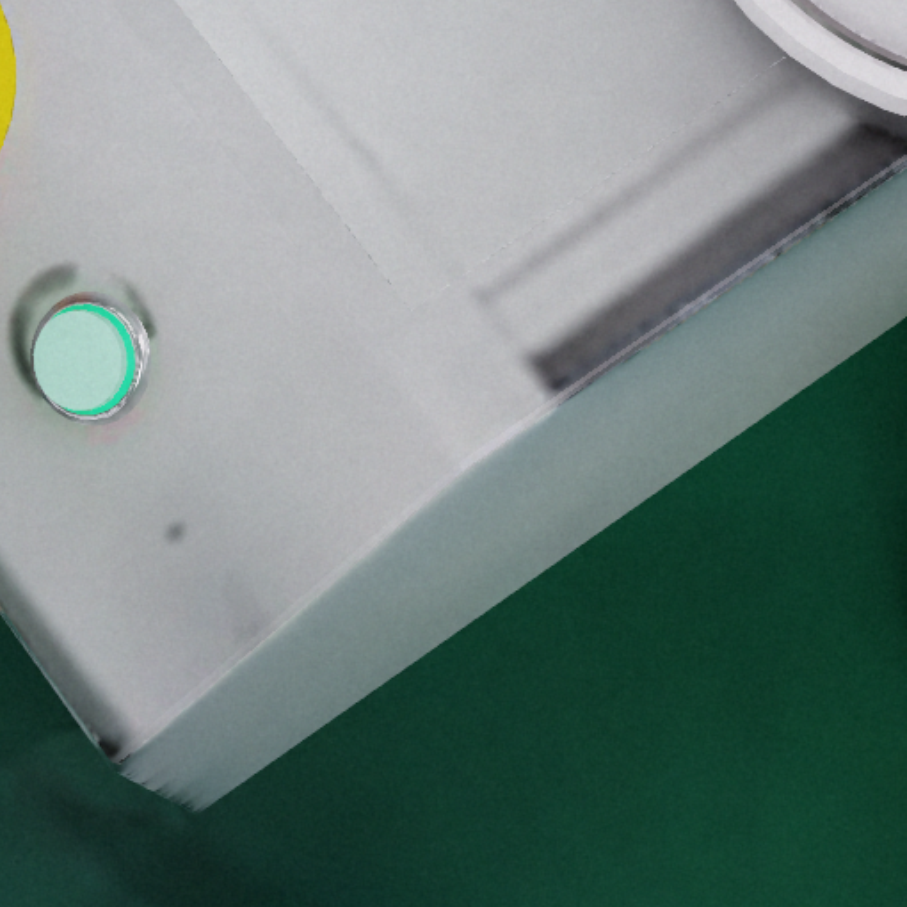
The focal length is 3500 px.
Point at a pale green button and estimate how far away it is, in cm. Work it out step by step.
Location: (63, 358)
Edges: (80, 309), (80, 410)
Span in pixels = 410 - 309 = 101 px
True span ≈ 1.3 cm
Distance = focal length × true span / span in pixels = 3500 × 1.3 / 101 = 45.0 cm
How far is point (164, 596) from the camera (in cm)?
46.4
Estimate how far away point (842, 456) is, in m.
0.593
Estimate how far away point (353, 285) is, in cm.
45.0
